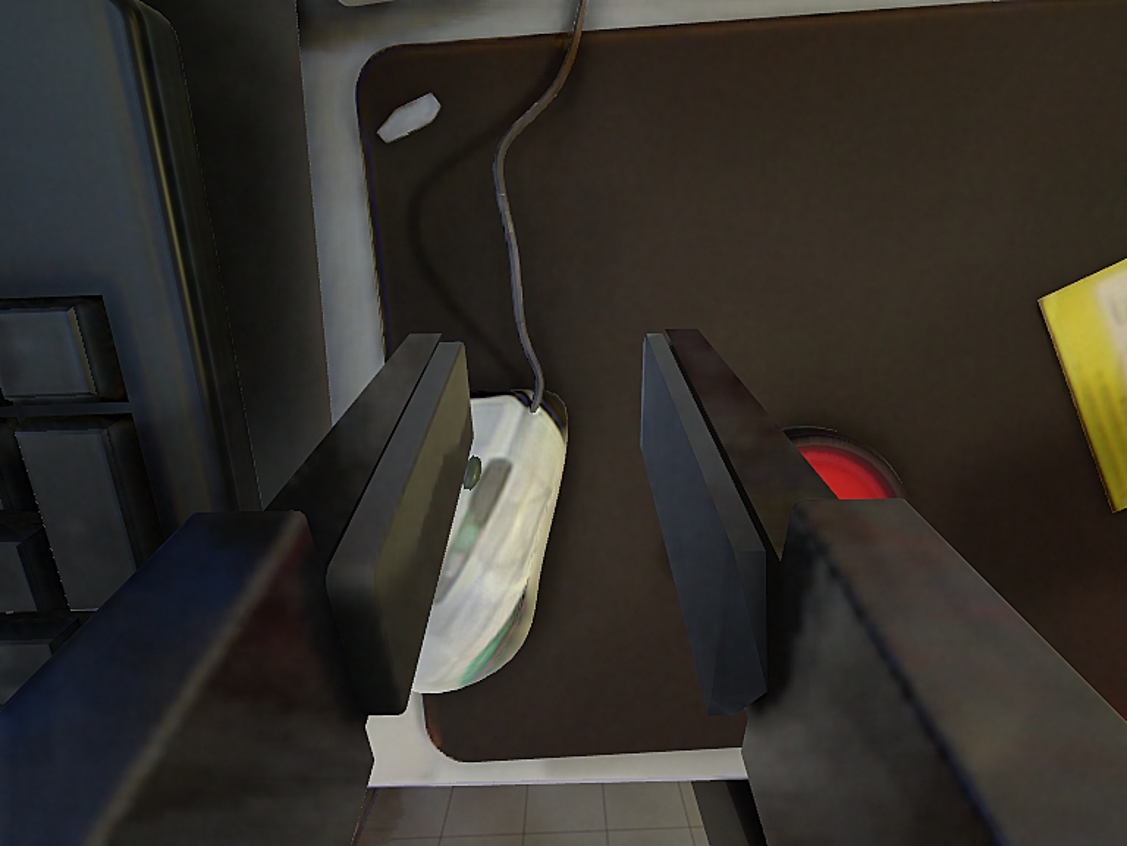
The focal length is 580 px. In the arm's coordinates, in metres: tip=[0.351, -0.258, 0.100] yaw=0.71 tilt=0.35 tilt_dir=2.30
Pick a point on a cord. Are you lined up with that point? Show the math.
Cord: pixel (575, 30)
Going straight down, the gripper lands at: (560, 355)
Offset right in the picture: about 0.008 m
Offset up in the picture: about 0.109 m
Picture right, in the arm's axes = (cos(yaw), sin(yaw)) = (cos(0.71), sin(0.71)) = (0.758, 0.652)
Picture up, in the arm's axes = (-sin(yaw), cos(yaw)) = (-0.652, 0.758)
Move = offset right * picture right + offset up * picture up = 0.008 * (0.758, 0.652) + 0.109 * (-0.652, 0.758) = (-0.065, 0.088) m
Goal = tip + move = (0.351, -0.258) + (-0.065, 0.088) = (0.286, -0.170) m
Length of the move = sqrt((-0.065)^2 + 0.088^2) = 0.109 m
Lined up (within 0.02 m)? 0.109 >= 0.02, so no
